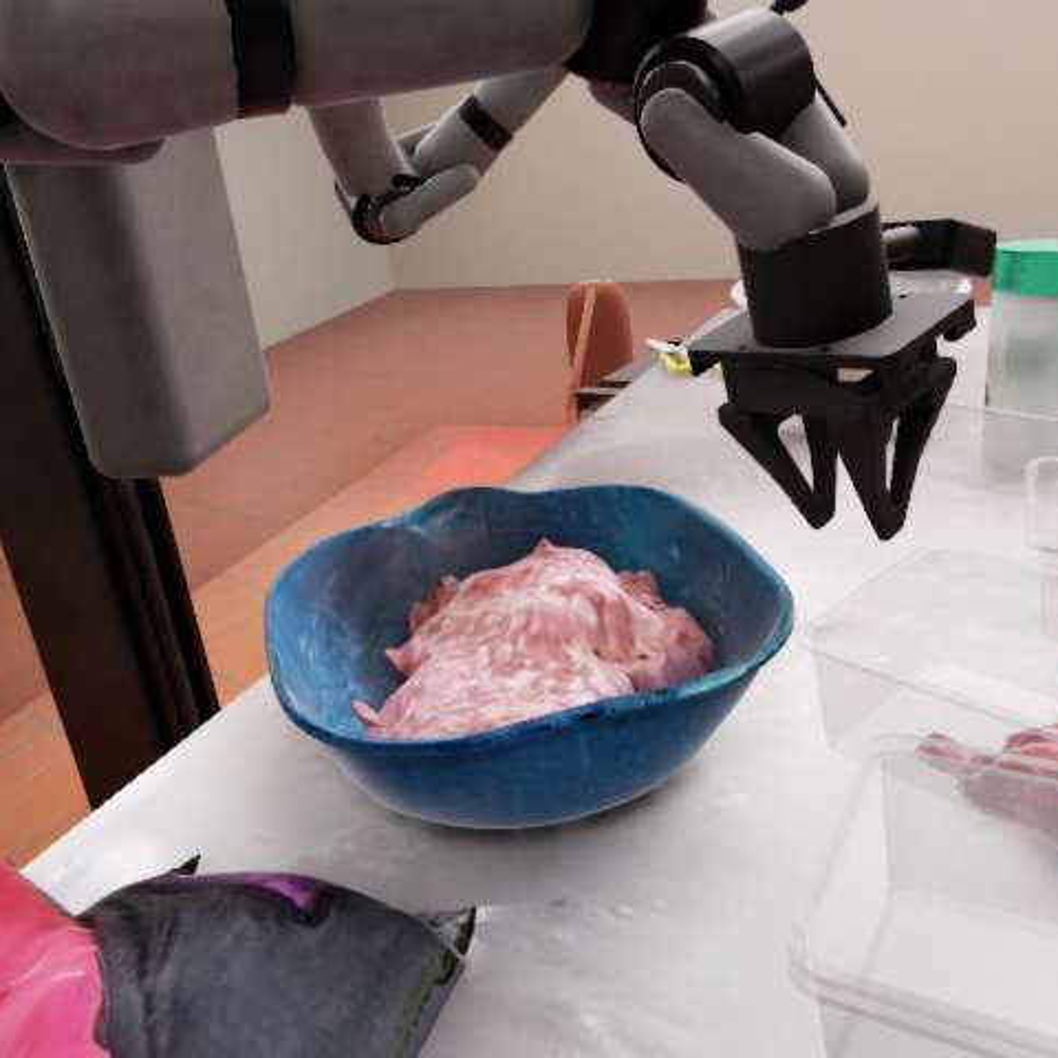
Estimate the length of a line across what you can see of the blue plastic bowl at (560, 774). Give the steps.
Physical span ≈ 22.8 cm
Edges: (267, 660), (780, 652)
Apparent span = √((780 − 267)² + (660 − 652)²) = 513 px
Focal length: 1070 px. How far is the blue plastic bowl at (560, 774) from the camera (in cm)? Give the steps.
Depth = focal length × physical span / apparent span = 1070 × 22.8 / 513 = 47.6 cm
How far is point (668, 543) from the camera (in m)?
0.593
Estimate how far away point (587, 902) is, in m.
0.435
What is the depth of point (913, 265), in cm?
48.0
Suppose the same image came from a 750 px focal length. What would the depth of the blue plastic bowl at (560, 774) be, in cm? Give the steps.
Depth = focal length × physical span / apparent span = 750 × 22.8 / 513 = 33.3 cm
